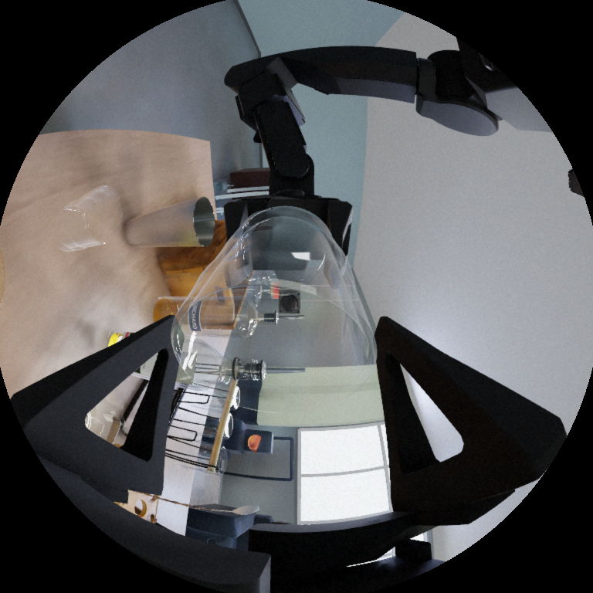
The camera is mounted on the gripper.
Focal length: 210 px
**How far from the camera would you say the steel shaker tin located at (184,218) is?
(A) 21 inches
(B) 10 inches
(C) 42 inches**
(B)

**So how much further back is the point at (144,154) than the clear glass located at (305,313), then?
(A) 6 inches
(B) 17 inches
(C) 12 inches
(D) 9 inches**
(A)

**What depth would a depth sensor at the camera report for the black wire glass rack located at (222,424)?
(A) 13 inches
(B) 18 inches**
(A)

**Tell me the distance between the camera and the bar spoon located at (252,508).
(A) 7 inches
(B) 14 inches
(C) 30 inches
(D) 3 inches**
(A)

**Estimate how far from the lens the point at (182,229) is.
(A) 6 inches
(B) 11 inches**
(B)

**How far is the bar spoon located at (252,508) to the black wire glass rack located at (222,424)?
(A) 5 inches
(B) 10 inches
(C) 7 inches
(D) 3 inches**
(C)

